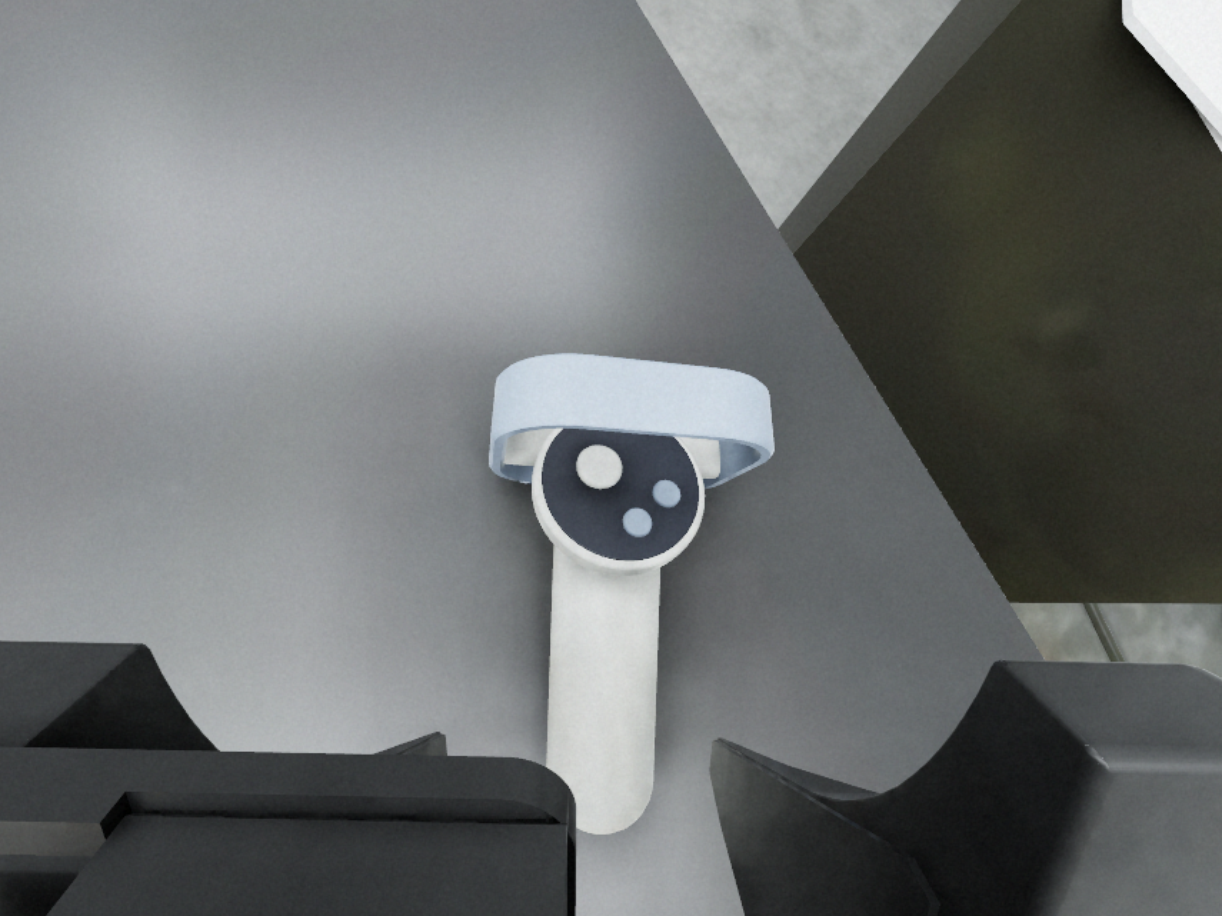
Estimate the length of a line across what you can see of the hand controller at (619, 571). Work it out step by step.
True size ≈ 13.2 cm
Opposite edges: (595, 834), (640, 360)
Apparent size = √((640 − 595)² + (834 − 360)²) = 476 px
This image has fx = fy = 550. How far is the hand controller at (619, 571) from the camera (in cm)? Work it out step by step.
Distance from the camera = focal length × true size / apparent size = 550 × 13.2 / 476 = 15.3 cm
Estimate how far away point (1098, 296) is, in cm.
54.0
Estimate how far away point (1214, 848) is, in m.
0.04
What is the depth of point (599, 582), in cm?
16.7
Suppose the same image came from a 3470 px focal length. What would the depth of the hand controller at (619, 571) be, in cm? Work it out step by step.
Distance from the camera = focal length × true size / apparent size = 3470 × 13.2 / 476 = 96.2 cm
